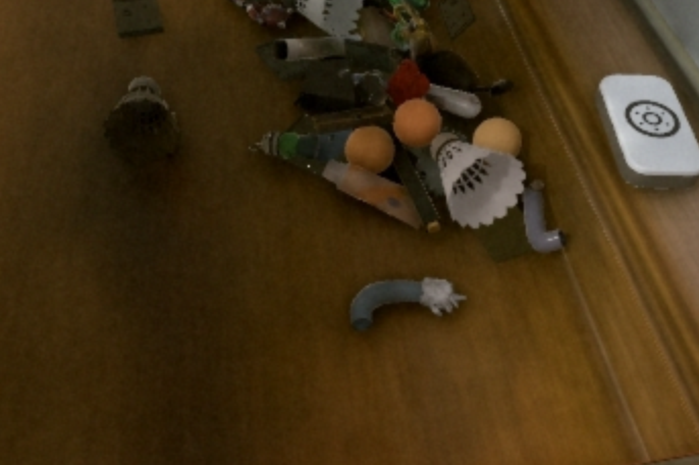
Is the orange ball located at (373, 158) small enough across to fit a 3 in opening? Yes.
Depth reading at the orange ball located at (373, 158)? 22 in.
